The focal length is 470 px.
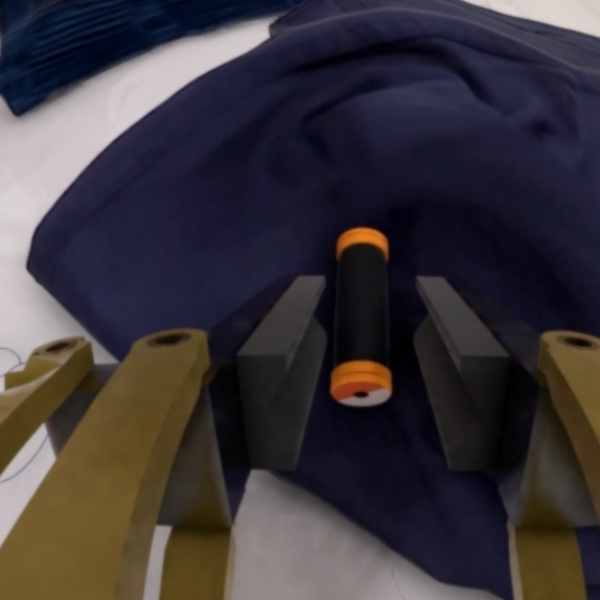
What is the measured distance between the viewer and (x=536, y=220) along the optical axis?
14.1cm

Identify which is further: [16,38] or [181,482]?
[16,38]

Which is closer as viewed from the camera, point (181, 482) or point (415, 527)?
point (181, 482)

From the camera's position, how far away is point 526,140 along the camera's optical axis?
0.157m

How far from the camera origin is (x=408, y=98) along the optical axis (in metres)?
0.165

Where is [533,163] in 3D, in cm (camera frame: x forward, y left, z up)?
(15.2, -8.1, 5.4)

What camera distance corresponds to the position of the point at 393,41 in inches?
6.86

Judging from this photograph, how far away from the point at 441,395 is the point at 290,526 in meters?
0.082

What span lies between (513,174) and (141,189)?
0.130 m

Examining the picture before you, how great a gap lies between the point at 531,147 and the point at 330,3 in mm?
126

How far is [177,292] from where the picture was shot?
6.00 inches

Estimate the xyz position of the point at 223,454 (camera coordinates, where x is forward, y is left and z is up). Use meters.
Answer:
(0.060, 0.011, -0.020)

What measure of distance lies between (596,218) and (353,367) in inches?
3.81

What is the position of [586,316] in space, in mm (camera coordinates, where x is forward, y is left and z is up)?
(116, -81, -1)

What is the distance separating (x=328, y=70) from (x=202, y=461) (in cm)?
16.3

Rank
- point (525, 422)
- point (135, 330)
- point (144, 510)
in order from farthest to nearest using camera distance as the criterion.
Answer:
1. point (135, 330)
2. point (525, 422)
3. point (144, 510)

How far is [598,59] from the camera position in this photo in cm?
23.0

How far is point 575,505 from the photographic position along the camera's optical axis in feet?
0.170

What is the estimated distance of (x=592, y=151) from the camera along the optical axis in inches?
6.15

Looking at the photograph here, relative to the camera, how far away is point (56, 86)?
9.50 inches

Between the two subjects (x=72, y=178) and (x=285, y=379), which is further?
(x=72, y=178)

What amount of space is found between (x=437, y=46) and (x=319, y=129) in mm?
64

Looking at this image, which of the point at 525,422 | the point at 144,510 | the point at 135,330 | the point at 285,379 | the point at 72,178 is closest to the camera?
the point at 144,510
